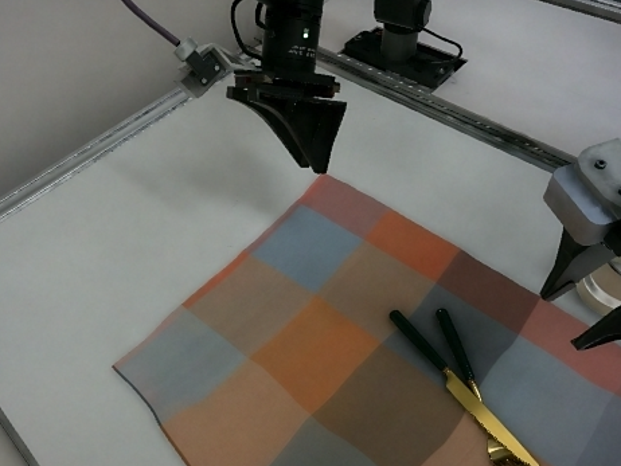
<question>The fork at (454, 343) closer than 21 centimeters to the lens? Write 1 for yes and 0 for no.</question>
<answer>0</answer>
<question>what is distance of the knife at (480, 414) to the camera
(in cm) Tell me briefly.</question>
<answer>47.6 centimeters, roughly.</answer>
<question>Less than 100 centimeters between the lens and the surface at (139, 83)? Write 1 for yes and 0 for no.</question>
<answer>1</answer>
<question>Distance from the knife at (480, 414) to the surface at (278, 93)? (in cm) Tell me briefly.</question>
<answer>Roughly 37.2 centimeters in a straight line.</answer>
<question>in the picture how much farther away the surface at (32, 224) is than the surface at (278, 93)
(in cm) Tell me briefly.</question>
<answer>20.6 centimeters.</answer>
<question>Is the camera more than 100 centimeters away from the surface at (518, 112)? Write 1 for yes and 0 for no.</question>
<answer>0</answer>
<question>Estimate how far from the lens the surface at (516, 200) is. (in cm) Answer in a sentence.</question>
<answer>I'd estimate 65.6 centimeters.</answer>
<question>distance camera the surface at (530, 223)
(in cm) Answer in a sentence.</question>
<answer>It's 63.1 centimeters away.</answer>
